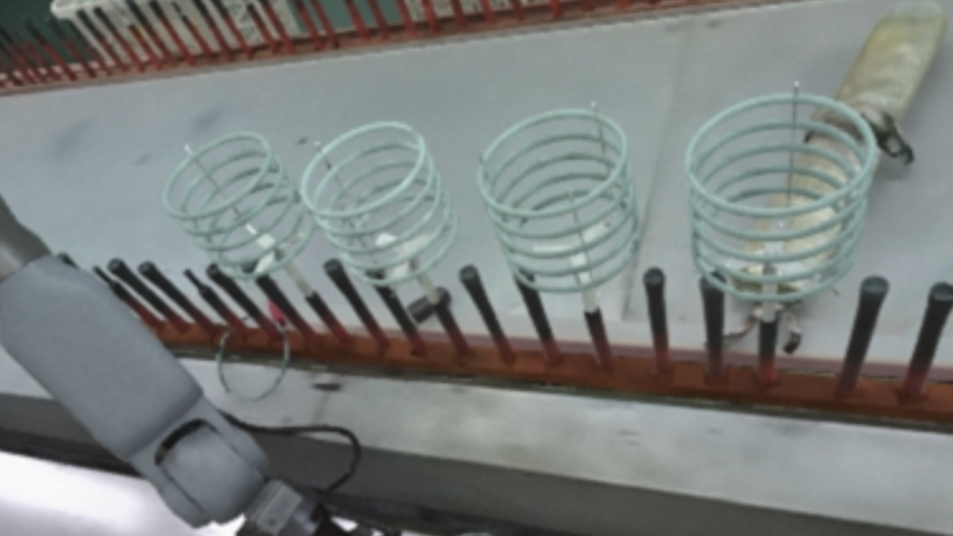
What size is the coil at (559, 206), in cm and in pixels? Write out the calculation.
Actual span ≈ 13.6 cm
Edge pixels: (544, 114), (574, 291)
Apparent span = √((574 - 544)² + (291 - 114)²) = 180 px
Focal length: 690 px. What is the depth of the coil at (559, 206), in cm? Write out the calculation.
Depth = focal length · actual span / apparent span = 690 · 13.6 / 180 = 52.1 cm
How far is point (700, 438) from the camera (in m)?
0.652
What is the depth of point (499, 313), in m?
0.800
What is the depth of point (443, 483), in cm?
80.6
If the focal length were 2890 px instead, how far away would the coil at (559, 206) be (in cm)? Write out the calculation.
Depth = focal length · actual span / apparent span = 2890 · 13.6 / 180 = 218.4 cm
